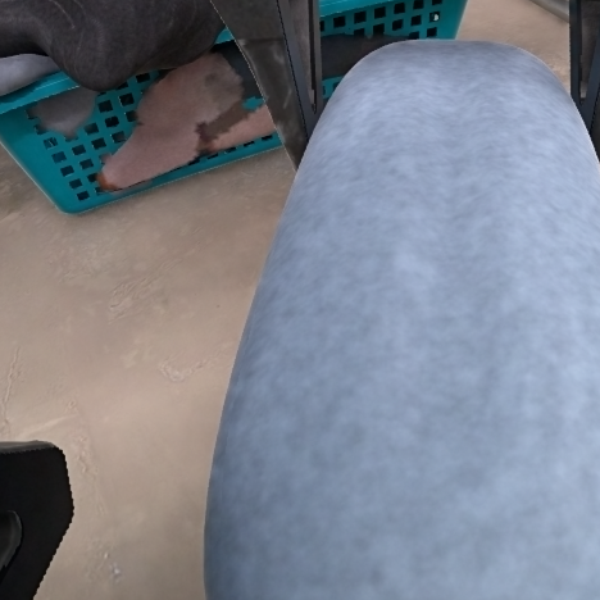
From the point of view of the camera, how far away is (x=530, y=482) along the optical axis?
6.3 cm

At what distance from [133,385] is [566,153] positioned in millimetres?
233

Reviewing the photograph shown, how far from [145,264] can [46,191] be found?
0.087 m

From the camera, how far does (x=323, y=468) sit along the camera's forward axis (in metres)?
0.069

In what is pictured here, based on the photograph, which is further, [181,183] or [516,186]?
[181,183]

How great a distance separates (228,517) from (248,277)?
25.7cm

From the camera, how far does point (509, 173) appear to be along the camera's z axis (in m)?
0.095

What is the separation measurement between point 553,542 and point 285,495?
2.9cm

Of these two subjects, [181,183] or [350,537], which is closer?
[350,537]

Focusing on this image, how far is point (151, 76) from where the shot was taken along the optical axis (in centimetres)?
32.2

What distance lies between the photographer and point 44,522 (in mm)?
85

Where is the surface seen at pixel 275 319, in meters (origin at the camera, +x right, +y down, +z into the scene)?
(-0.003, 0.003, 0.087)

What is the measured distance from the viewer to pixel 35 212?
0.403 meters

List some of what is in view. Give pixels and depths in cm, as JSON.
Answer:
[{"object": "blue glasses case", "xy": [418, 230], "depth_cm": 9.0}, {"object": "turquoise plastic basket", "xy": [8, 125], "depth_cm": 31.3}]

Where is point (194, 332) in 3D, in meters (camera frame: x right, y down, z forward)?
(-0.052, 0.017, 0.304)

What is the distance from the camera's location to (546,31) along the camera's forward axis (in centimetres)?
48.5

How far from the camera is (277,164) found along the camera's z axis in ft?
1.293
